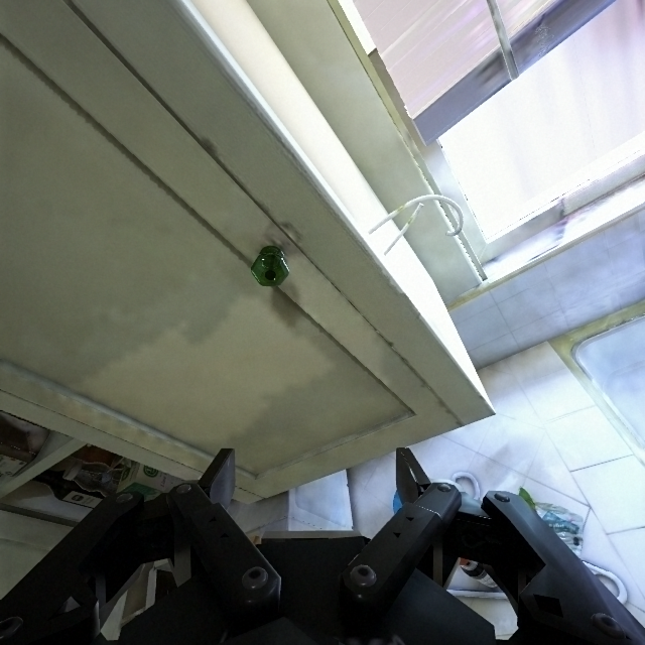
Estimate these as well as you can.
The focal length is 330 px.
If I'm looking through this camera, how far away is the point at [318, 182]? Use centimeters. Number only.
24.5
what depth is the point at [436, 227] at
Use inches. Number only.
24.4
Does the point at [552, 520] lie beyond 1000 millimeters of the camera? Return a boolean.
false
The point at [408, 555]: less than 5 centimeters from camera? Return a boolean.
false
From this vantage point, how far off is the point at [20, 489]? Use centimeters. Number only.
72.9
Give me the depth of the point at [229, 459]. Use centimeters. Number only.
15.6
